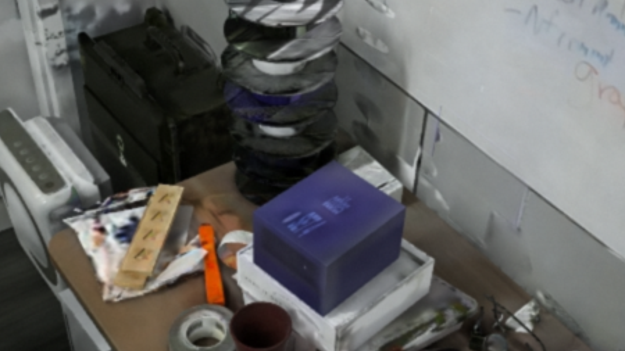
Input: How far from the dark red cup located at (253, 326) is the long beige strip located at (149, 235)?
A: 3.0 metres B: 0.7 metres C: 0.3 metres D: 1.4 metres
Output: C
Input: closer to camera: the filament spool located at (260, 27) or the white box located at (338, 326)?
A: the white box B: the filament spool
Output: A
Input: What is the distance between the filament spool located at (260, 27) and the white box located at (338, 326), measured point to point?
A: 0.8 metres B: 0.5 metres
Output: B
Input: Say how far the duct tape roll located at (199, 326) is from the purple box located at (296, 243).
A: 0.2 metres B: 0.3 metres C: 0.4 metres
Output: B
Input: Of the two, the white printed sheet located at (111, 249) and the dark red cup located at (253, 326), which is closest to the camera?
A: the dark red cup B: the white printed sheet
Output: A
